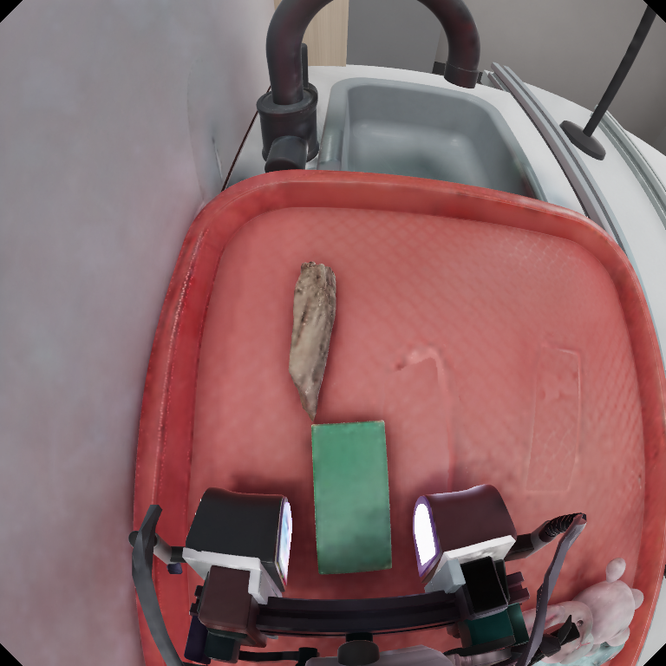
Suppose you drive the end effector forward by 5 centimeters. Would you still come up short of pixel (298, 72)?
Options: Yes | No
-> Yes
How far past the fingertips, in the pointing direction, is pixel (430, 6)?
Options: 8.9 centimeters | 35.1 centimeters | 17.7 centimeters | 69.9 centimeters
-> 8.9 centimeters
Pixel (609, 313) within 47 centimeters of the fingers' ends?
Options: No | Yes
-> Yes
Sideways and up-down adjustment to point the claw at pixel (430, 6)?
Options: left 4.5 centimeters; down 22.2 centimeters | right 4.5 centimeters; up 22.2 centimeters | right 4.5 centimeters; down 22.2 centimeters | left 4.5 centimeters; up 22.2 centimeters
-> right 4.5 centimeters; up 22.2 centimeters
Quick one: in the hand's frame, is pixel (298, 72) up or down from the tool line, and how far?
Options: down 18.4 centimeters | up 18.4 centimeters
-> up 18.4 centimeters
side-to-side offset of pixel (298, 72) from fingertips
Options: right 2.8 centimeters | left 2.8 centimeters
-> left 2.8 centimeters
